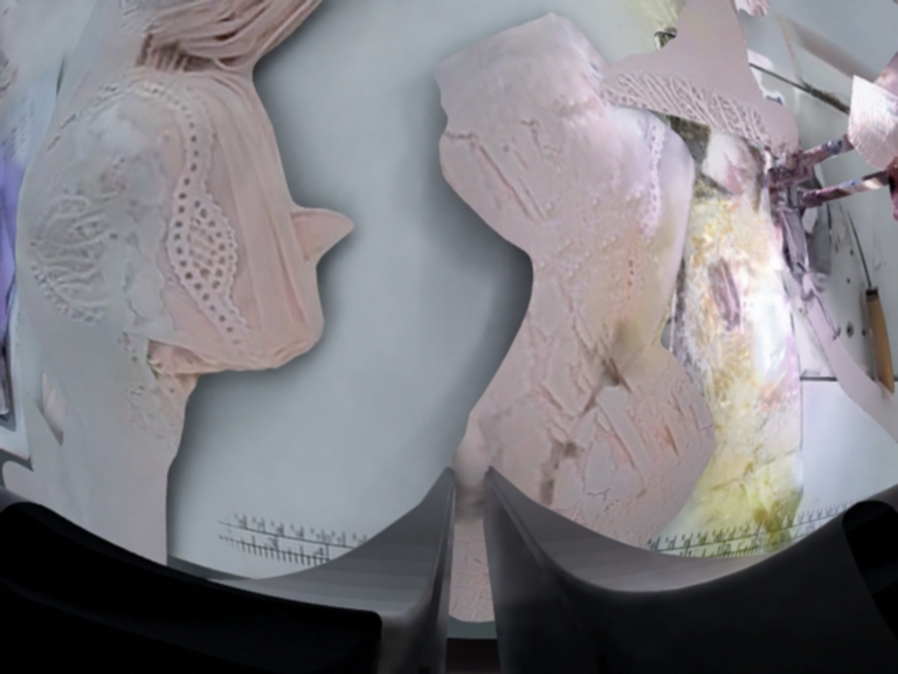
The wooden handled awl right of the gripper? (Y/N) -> Y.
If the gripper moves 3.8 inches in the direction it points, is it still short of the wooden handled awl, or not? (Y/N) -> N.
